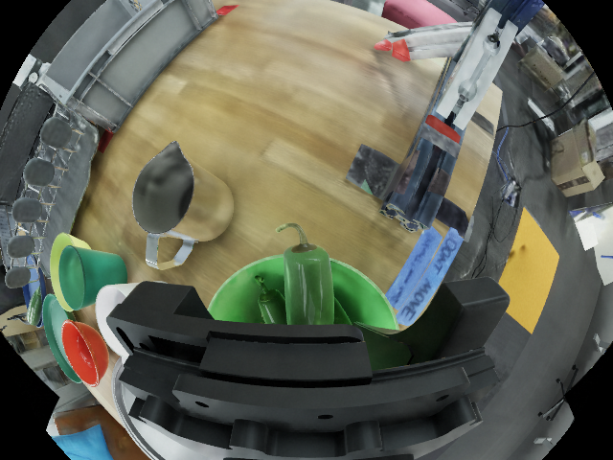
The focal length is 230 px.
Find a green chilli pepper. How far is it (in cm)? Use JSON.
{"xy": [312, 299], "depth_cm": 13.2}
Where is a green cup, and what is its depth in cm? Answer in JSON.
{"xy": [101, 269], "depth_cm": 18.3}
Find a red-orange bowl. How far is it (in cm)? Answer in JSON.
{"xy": [84, 354], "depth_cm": 21.0}
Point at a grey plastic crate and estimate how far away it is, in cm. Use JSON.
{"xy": [134, 52], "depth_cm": 19.6}
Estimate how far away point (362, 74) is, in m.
0.244
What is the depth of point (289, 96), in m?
0.245
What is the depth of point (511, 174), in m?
0.962
